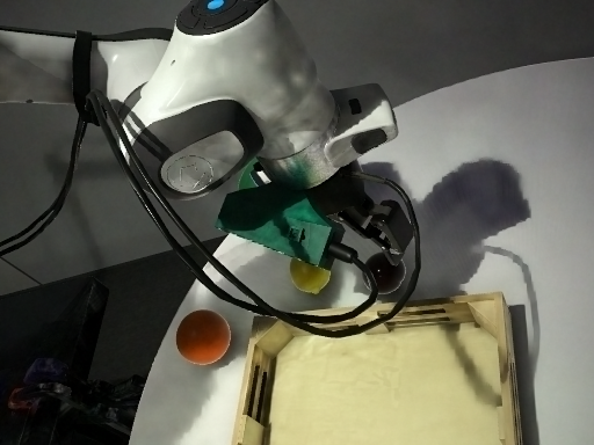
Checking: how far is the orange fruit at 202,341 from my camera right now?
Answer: 75.0 centimeters.
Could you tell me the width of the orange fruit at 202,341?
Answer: 6.9 centimeters.
